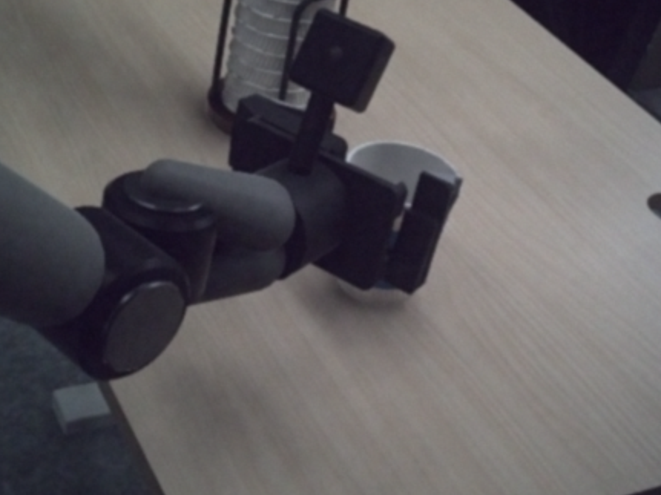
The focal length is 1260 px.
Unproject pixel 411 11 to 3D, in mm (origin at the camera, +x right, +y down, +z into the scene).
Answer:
(82, -238, 1261)

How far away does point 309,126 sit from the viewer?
0.651 metres

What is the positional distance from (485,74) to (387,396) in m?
0.482

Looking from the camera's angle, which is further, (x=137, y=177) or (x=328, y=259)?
(x=328, y=259)

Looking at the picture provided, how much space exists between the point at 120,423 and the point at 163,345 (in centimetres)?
17.7

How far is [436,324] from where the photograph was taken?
33.46 inches

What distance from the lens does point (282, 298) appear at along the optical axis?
2.764 feet

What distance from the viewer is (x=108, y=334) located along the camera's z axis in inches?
21.32

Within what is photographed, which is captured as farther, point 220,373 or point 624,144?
point 624,144

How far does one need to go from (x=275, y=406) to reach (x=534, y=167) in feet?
1.286

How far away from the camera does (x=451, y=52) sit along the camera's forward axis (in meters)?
1.200

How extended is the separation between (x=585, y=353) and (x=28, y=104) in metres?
0.467

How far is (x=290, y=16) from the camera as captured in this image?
94.6cm

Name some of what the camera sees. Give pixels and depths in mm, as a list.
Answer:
- black wire cup holder (213, 98): 1016 mm

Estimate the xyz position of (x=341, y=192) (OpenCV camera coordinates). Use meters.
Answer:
(0.006, -0.030, 0.673)

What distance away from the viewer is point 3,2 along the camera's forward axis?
1.117m

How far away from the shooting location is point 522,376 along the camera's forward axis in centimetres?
82.1

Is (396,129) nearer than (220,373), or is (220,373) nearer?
(220,373)
